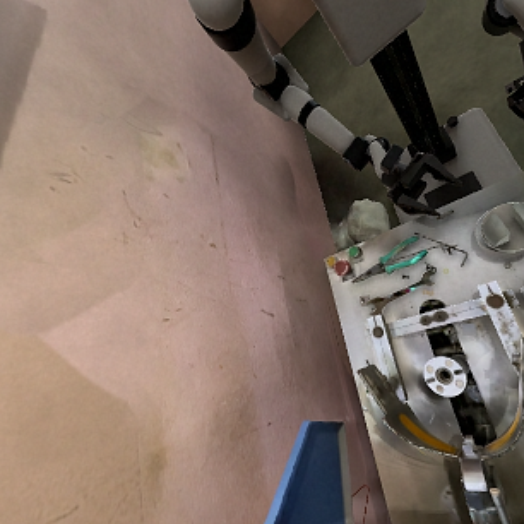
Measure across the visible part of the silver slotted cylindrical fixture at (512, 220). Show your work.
Actual span ≈ 7.6 cm
Edges: (512, 202), (512, 251)
Span in pixels = 251 - 202 = 49 px
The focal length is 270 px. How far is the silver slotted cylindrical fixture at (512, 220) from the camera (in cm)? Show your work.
Depth = focal length × actual span / span in pixels = 270 × 7.6 / 49 = 41.9 cm
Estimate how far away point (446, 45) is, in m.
1.479
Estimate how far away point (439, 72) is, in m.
1.472
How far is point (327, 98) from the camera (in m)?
1.945
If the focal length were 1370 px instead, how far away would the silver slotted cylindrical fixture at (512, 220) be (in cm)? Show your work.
Depth = focal length × actual span / span in pixels = 1370 × 7.6 / 49 = 212.5 cm
